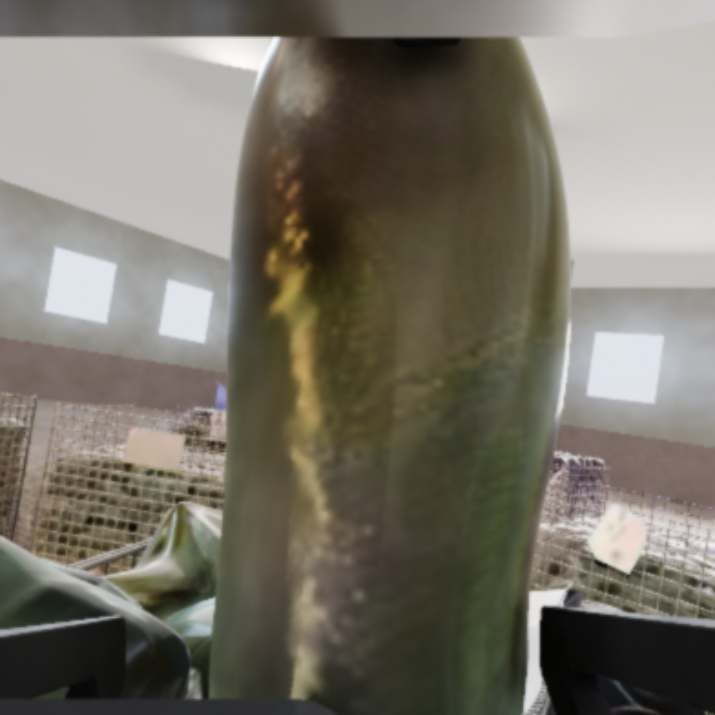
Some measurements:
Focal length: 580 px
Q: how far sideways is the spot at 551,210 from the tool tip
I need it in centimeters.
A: Close to 4.9 centimeters to the right.
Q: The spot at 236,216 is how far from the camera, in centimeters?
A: The camera is 14.9 centimeters from the spot at 236,216.
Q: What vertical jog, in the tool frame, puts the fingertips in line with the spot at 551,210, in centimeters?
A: A correction of 9.4 centimeters up.
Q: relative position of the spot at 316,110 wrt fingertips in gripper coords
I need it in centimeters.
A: It's 0.3 centimeters to the left, 11.6 centimeters up and 0.9 centimeters forward.
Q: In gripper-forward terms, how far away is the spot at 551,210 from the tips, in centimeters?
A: About 0.8 centimeters.
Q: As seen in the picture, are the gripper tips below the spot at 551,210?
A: Yes.
